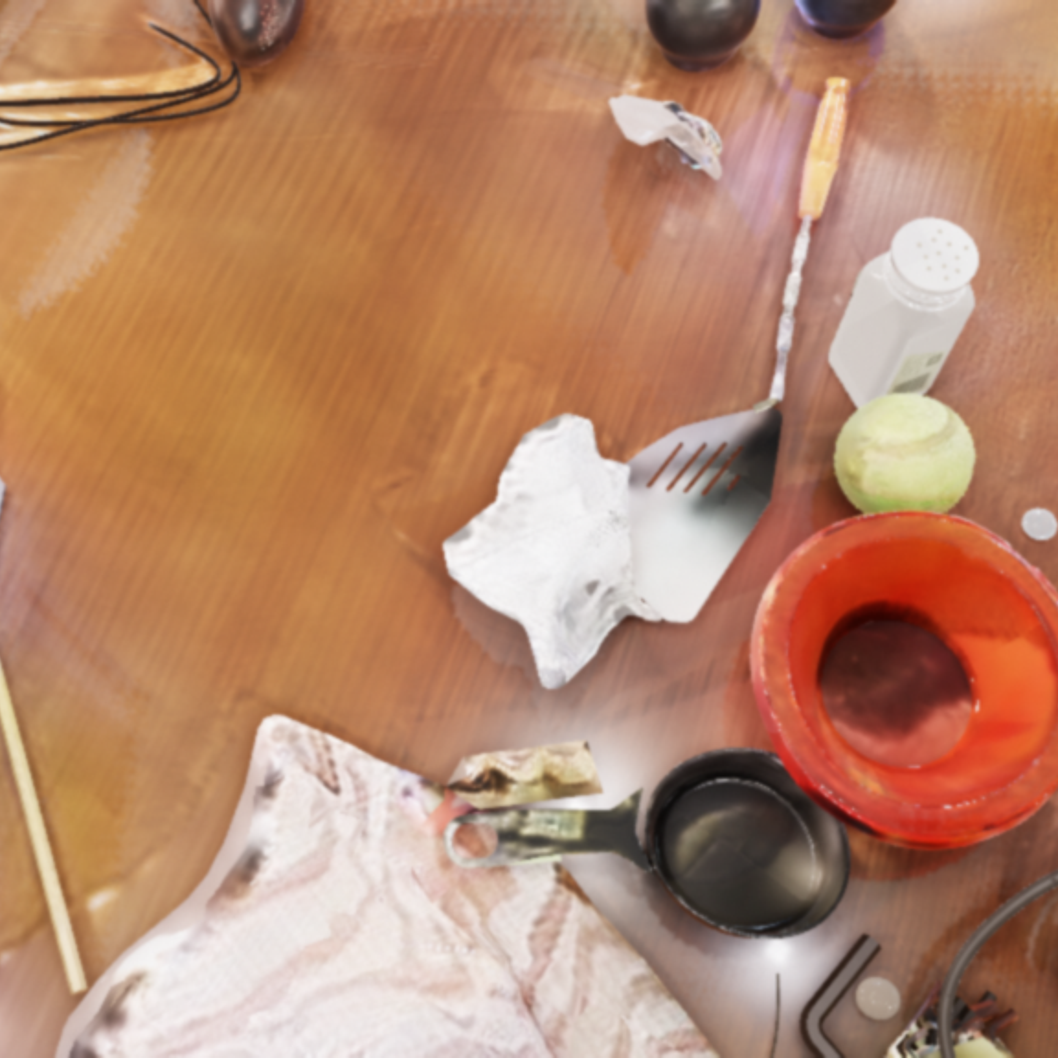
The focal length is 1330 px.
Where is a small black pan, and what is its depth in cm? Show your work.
Pixel: (783, 847)
Endpoints: (670, 771), (819, 923)
Span in pixels = sqrt((819 - 670)**2 + (923 - 771)**2) = 213 px
Physical span ~ 8.9 cm
Depth = focal length * physical span / span in pixels = 1330 * 8.9 / 213 = 55.6 cm
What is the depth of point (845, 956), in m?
0.585
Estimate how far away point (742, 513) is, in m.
0.673
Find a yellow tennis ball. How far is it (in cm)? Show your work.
Pixel: (888, 465)
Endpoints: (836, 453), (975, 453)
Span in pixels = 975 - 836 = 139 px
Physical span ~ 6.3 cm
Depth = focal length * physical span / span in pixels = 1330 * 6.3 / 139 = 60.3 cm
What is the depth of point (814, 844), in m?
0.606
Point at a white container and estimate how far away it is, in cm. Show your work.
Pixel: (886, 329)
Endpoints: (843, 316), (945, 359)
Span in pixels = sqrt((945 - 843)**2 + (359 - 316)**2) = 111 px
Physical span ~ 5.5 cm
Depth = focal length * physical span / span in pixels = 1330 * 5.5 / 111 = 65.9 cm
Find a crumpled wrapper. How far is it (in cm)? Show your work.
Pixel: (518, 568)
Endpoints: (501, 476), (622, 618)
Span in pixels = sqrt((622 - 501)**2 + (618 - 476)**2) = 187 px
Physical span ~ 9.1 cm
Depth = focal length * physical span / span in pixels = 1330 * 9.1 / 187 = 64.7 cm
